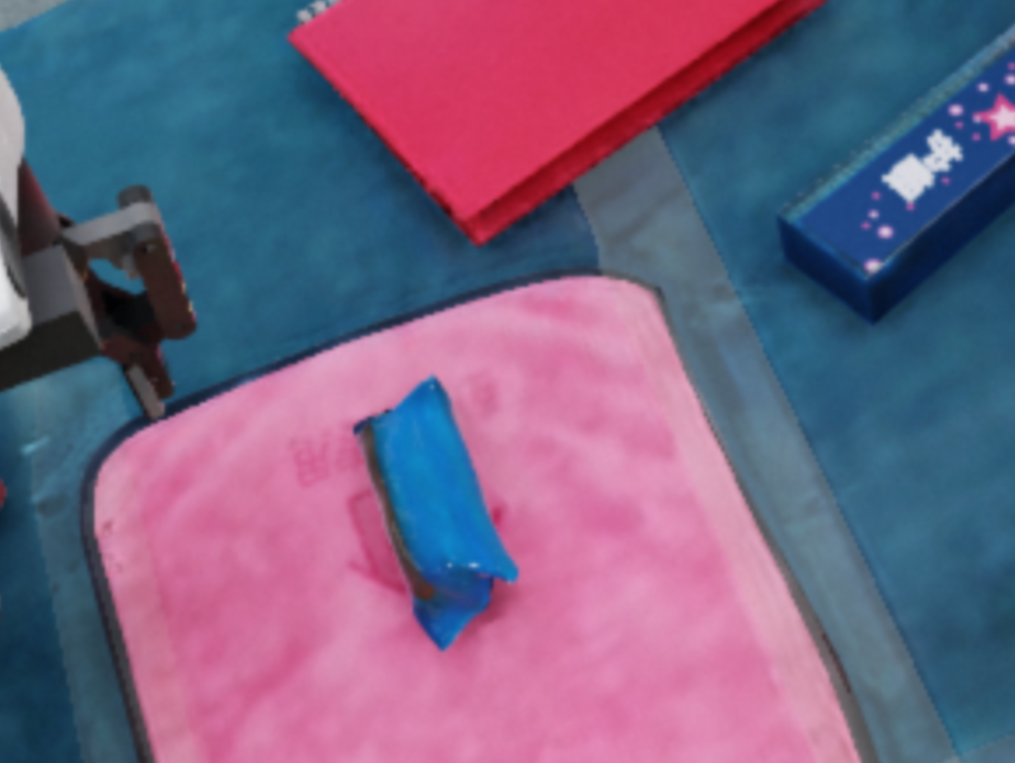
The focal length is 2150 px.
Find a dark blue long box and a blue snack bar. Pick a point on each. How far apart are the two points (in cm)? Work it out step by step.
Dark blue long box: at (995, 124), depth ≈ 97.9 cm
Blue snack bar: at (425, 544), depth ≈ 91.3 cm
Gap in the image plane ≈ 31.9 cm
Depth gap = 97.9 - 91.3 = 6.6 cm
Total distance = √(gap in the image plane² + depth gap²) = √(31.9² + 6.6²) = 32.6 cm
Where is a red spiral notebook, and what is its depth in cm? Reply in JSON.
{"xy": [551, 47], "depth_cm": 107.2}
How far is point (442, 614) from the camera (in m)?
0.92
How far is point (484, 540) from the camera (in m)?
0.91
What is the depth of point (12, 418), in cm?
104.5
